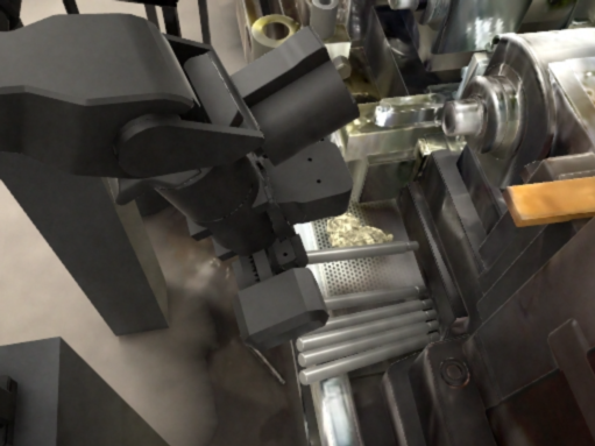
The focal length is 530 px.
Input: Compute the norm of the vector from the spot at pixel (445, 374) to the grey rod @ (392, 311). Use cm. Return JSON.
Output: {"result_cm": 10.9}
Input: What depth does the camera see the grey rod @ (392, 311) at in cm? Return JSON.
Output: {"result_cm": 53.5}
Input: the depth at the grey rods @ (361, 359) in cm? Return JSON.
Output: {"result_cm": 48.9}
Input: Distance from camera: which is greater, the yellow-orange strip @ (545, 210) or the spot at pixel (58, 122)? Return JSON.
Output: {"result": "yellow-orange strip @ (545, 210)"}
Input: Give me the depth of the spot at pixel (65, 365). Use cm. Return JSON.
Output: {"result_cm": 54.4}
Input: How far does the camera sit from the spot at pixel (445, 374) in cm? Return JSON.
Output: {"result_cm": 43.4}
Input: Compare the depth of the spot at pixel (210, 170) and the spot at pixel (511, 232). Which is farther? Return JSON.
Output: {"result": "spot at pixel (511, 232)"}
